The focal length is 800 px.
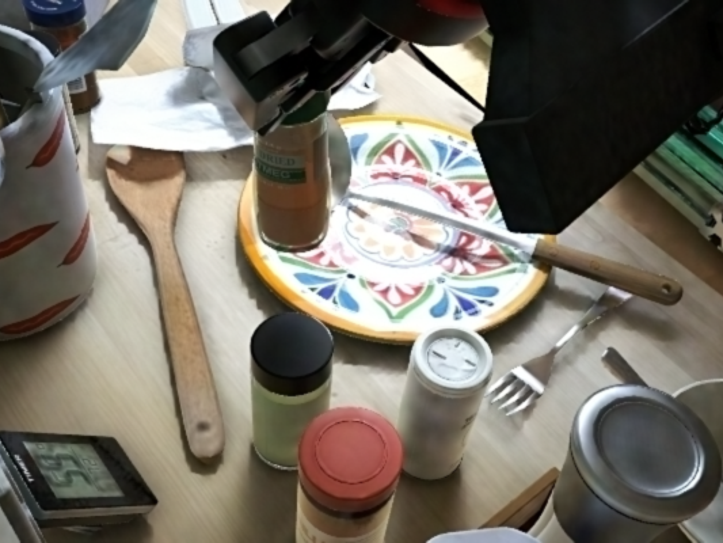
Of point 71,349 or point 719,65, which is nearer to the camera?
point 719,65

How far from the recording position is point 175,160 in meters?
0.71

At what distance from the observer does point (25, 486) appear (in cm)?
43.0

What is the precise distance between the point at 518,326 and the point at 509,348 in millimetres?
24

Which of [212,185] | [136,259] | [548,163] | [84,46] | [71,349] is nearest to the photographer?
[548,163]

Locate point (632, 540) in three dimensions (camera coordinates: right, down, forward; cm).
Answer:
(11.9, 11.8, 34.8)

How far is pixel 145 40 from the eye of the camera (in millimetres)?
849

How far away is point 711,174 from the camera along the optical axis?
0.80 metres

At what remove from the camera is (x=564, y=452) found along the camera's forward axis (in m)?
0.56

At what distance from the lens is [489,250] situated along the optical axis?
2.209ft

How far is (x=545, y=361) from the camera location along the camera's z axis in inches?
23.70

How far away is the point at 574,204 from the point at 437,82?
25.26 inches

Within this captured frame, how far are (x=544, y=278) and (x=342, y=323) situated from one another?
171 mm

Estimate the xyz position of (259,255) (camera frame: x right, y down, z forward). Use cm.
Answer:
(-8.0, -1.2, 63.7)

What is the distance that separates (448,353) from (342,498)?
0.12 m

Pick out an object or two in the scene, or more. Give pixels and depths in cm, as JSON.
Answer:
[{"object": "grey flat utensil", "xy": [109, 42], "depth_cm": 42.7}, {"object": "wooden utensil", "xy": [160, 194], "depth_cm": 68.6}, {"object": "fork", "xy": [537, 380], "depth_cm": 59.6}, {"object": "white shaker can", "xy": [440, 424], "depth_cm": 48.2}]

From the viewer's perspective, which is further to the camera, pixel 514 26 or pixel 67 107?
pixel 67 107

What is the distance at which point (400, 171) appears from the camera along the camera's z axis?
2.405 feet
